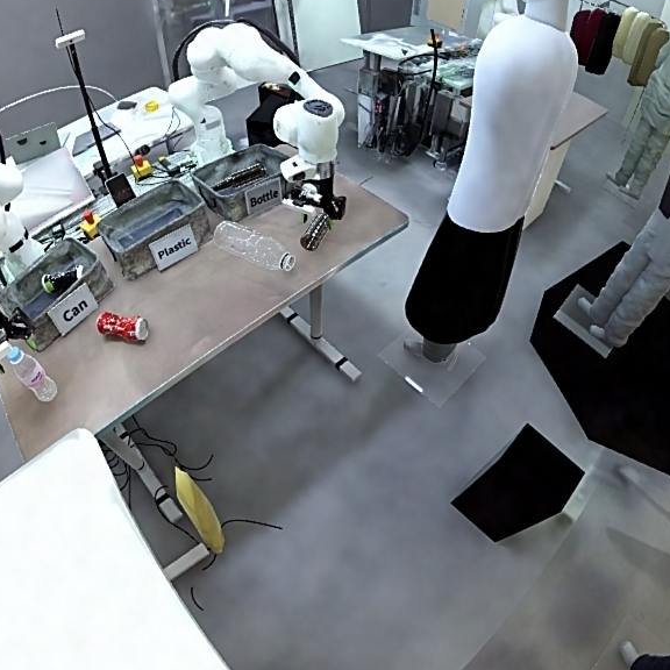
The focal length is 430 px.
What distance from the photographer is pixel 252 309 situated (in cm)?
99.6

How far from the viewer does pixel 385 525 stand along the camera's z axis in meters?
1.510

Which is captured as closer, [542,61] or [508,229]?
[542,61]

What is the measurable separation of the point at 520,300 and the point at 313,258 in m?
1.535

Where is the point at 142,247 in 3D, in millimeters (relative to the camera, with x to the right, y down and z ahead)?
(-492, -225, 1002)

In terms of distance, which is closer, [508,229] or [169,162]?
[508,229]

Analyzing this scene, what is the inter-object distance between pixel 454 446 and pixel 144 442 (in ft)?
4.312

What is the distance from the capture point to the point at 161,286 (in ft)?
3.393

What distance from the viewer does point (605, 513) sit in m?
1.504

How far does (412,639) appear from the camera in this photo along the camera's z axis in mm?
1248

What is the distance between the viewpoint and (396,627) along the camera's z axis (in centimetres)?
127.6

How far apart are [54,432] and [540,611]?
173.1cm

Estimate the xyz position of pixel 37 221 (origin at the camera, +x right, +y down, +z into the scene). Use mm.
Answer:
(-1132, -435, 1316)

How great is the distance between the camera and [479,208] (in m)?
1.094

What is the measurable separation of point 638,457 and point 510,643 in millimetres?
1071

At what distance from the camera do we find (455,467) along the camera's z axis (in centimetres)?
165.1

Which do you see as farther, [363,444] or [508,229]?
[363,444]
